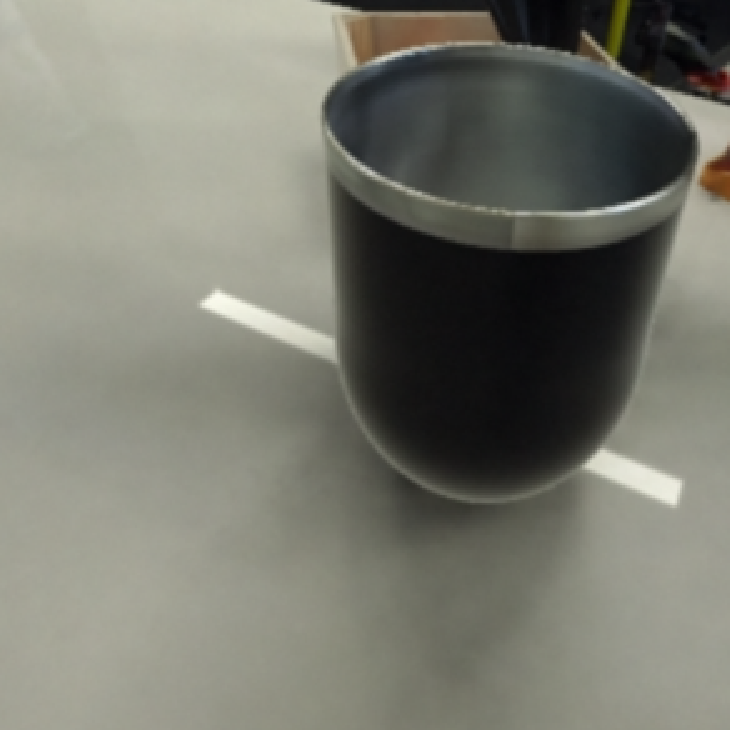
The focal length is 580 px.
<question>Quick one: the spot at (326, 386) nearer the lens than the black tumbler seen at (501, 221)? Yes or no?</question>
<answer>no</answer>
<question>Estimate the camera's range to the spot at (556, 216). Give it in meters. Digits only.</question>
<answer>0.091</answer>
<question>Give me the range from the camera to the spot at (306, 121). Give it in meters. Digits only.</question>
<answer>0.370</answer>
